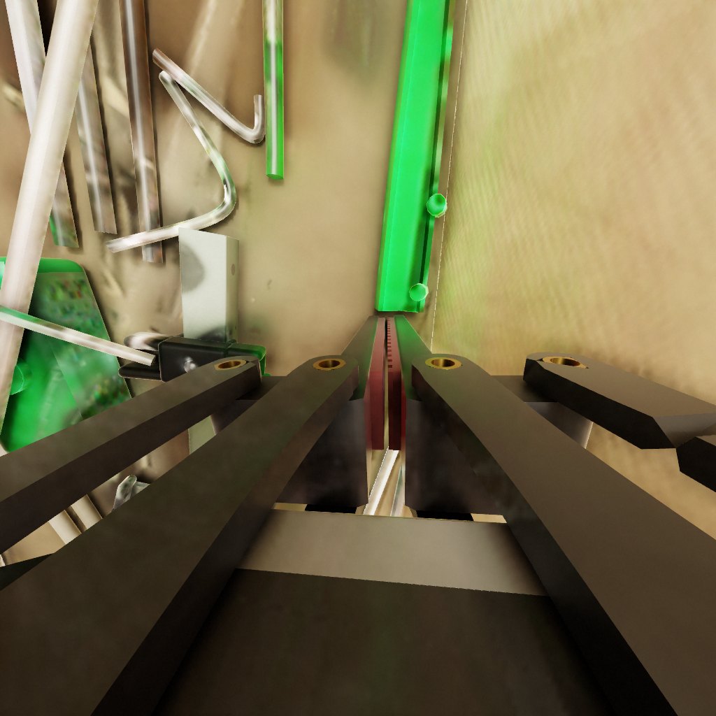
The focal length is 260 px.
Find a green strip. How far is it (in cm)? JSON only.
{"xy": [398, 232], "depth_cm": 10.6}
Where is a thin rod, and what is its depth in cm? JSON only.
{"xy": [88, 108], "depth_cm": 8.4}
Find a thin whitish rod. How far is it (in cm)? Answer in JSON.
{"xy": [66, 77], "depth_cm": 6.5}
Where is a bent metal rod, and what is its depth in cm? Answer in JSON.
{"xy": [218, 159], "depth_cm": 9.3}
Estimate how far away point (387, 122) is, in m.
0.099
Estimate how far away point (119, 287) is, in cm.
10.7
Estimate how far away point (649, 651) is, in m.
0.011
